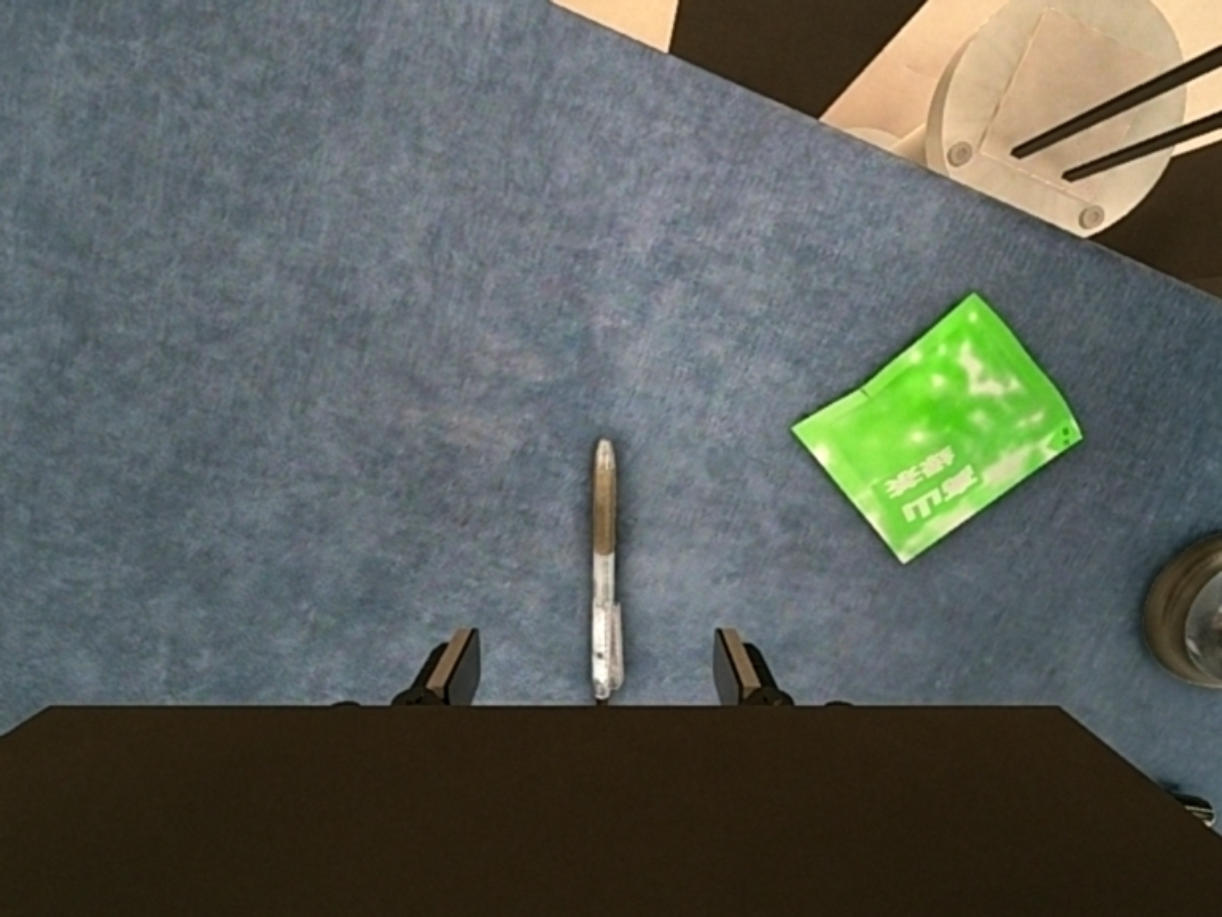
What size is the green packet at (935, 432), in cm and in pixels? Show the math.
Real size ≈ 10.1 cm
Edge pixels: (849, 497), (1032, 361)
Size in the image = √((1032 - 849)² + (497 - 361)²) = 228 px
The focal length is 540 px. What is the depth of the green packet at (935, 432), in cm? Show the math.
Distance = focal length · real size / size in the image = 540 · 10.1 / 228 = 23.9 cm
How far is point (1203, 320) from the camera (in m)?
0.25
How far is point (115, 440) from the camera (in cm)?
25.5
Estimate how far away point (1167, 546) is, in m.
0.27
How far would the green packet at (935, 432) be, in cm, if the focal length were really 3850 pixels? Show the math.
Distance = focal length · real size / size in the image = 3850 · 10.1 / 228 = 170.5 cm
